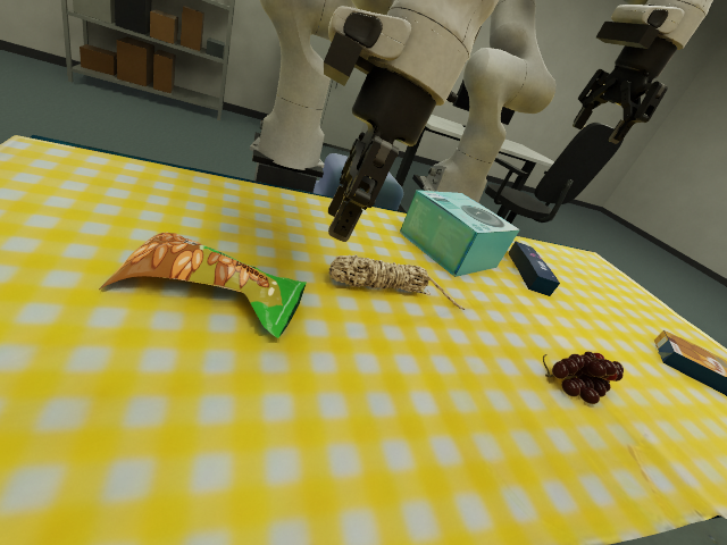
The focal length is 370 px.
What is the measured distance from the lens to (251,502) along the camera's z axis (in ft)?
0.89

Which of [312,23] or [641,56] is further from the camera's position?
[312,23]

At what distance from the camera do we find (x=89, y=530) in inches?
8.98

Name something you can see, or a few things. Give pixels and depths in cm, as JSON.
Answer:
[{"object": "speckled rope", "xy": [369, 276], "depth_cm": 53.5}, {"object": "dark blue carton", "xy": [532, 260], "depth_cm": 78.7}, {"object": "dark red grapes", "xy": [594, 383], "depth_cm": 51.7}, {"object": "teal box", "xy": [431, 227], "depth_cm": 71.2}, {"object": "snack bag", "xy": [173, 253], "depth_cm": 40.4}]

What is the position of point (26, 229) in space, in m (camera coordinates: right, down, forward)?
(-0.396, -0.050, 0.430)

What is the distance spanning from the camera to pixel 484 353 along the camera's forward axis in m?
0.52

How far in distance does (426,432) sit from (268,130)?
751mm

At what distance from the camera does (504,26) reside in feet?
3.00

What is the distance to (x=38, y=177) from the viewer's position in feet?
1.72

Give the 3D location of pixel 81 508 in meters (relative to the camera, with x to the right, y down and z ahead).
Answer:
(-0.182, 0.152, 0.236)

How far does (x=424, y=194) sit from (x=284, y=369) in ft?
1.53

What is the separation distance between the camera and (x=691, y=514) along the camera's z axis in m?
0.39

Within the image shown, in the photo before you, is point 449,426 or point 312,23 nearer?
point 449,426

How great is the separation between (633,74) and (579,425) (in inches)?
23.59

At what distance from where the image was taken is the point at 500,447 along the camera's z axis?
1.272 feet

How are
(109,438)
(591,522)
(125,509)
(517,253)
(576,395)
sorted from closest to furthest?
1. (125,509)
2. (109,438)
3. (591,522)
4. (576,395)
5. (517,253)

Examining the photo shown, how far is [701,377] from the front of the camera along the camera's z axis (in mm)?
650

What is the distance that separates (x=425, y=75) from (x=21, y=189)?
0.54 metres
